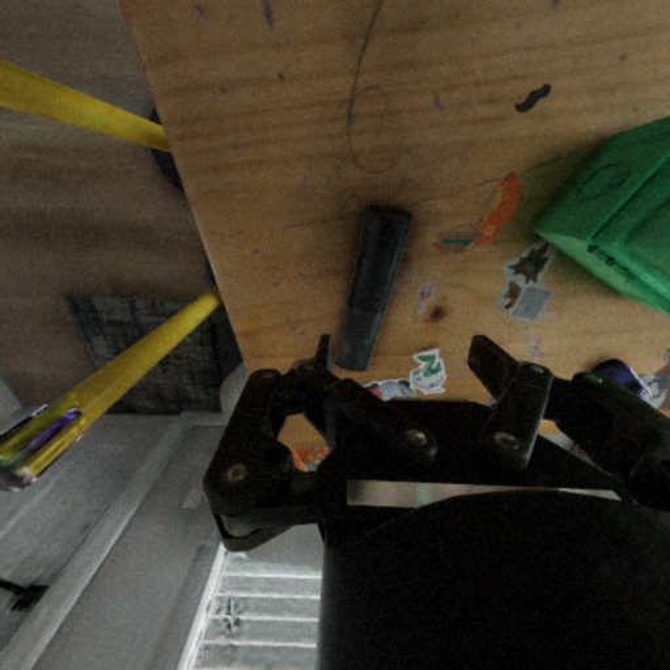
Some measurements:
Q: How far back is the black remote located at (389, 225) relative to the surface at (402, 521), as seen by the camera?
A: 14.7 centimetres
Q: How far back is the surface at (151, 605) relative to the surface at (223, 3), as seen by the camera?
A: 71.0 centimetres
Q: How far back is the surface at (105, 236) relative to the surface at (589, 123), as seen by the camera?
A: 93.7 centimetres
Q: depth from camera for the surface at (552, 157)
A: 18.0 centimetres
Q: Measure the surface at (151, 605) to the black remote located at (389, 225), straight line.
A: 139.3 centimetres
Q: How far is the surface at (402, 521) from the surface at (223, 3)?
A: 26.3 centimetres
